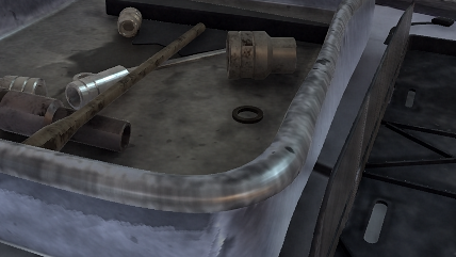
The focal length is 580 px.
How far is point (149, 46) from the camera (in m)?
0.430
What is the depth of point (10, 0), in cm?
45.0
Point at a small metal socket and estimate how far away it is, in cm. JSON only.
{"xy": [126, 26], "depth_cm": 44.5}
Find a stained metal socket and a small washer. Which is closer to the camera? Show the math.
Stained metal socket: at (258, 62), depth ≈ 36.1 cm
Small washer: at (241, 119), depth ≈ 32.5 cm
Compare the depths: 32.5 < 36.1
Closer: small washer
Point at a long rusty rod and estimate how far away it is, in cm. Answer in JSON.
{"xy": [41, 140], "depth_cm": 24.8}
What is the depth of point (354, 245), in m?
0.233
